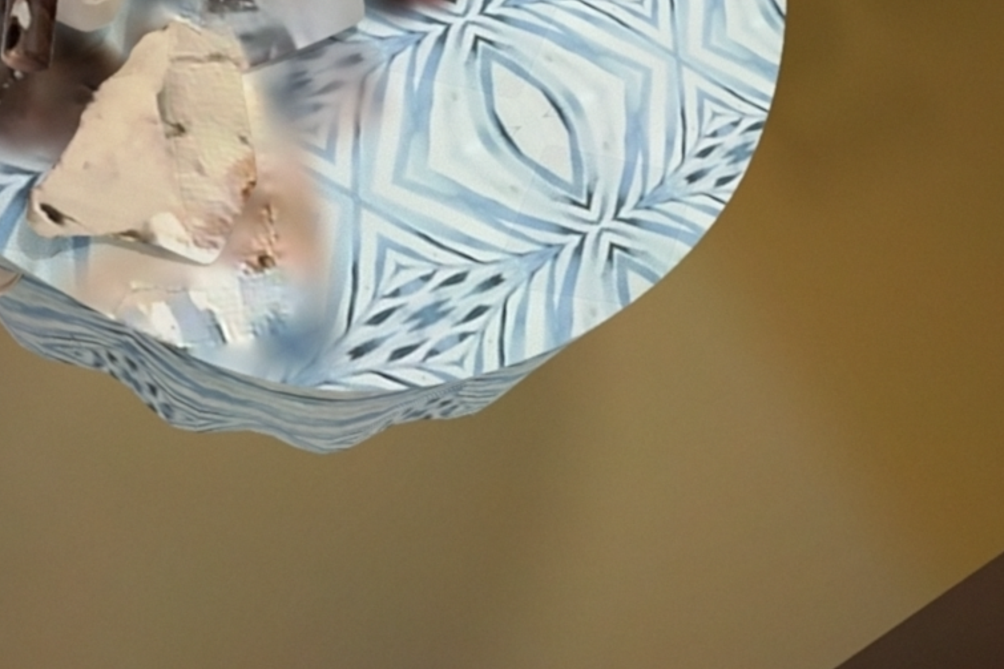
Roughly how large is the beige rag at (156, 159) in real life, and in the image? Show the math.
True size ≈ 10.3 cm
Edge pixels: (83, 112), (240, 214)
Size in the image = sqrt((240 - 83)^2 + (214 - 112)^2) = 187 px
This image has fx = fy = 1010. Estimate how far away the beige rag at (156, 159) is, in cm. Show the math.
Distance from the camera = focal length * true size / size in the image = 1010 * 10.3 / 187 = 55.6 cm
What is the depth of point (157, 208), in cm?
56.4
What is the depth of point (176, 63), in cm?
59.2
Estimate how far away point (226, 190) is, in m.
0.582
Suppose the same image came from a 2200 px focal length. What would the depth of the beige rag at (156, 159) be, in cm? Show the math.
Distance from the camera = focal length * true size / size in the image = 2200 * 10.3 / 187 = 121.2 cm
